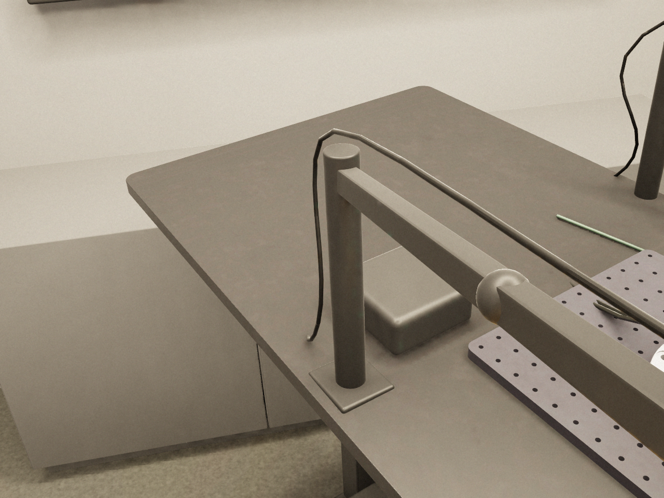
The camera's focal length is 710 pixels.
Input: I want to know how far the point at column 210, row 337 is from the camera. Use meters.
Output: 1.68 m
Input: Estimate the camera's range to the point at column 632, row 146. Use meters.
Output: 1.74 m
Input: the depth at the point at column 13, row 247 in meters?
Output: 1.46 m
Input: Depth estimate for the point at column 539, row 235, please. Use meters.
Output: 0.94 m
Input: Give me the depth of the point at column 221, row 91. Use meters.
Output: 1.81 m
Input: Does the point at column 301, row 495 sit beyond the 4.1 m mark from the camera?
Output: no
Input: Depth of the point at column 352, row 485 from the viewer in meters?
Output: 1.49 m
